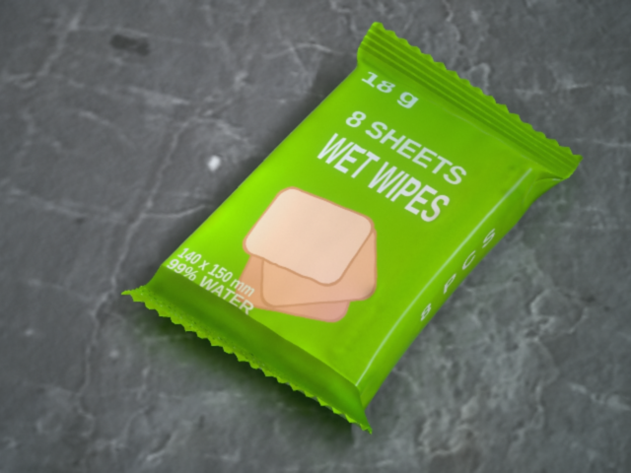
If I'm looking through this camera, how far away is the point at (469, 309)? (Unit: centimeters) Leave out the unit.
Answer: 37.2
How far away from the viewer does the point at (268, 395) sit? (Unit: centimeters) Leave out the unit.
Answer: 36.1
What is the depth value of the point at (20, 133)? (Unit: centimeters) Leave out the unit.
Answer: 40.0
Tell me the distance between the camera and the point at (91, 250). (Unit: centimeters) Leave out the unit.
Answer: 38.2
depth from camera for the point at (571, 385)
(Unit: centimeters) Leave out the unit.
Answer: 36.1
